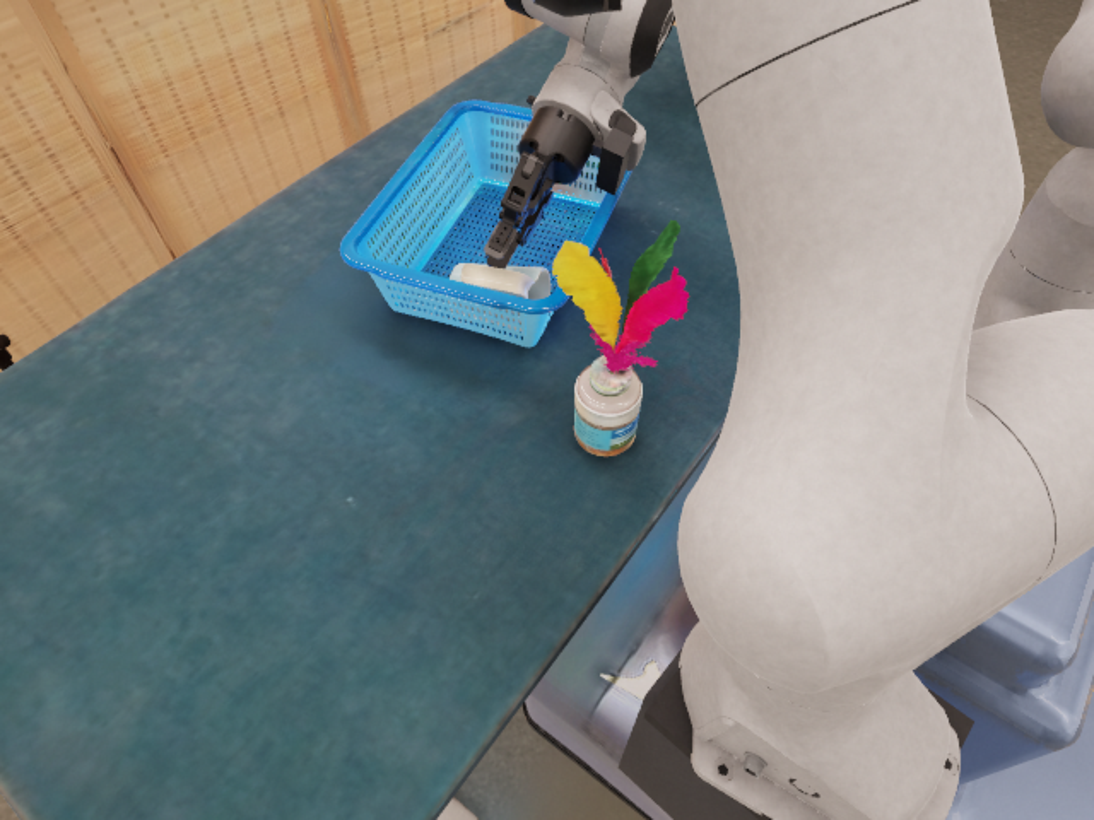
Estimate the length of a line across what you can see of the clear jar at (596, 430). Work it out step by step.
Actual span ~ 6.4 cm
Endpoints: (574, 428), (635, 436)
Span in the image = sqrt((635 - 574)**2 + (436 - 428)**2) = 62 px
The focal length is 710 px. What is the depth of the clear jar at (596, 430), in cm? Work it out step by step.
Depth = focal length * actual span / span in the image = 710 * 6.4 / 62 = 73.3 cm
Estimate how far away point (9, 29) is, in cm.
114.3
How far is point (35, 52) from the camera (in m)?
1.18
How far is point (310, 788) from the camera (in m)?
0.57
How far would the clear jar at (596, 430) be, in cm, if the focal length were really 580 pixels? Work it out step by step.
Depth = focal length * actual span / span in the image = 580 * 6.4 / 62 = 59.9 cm
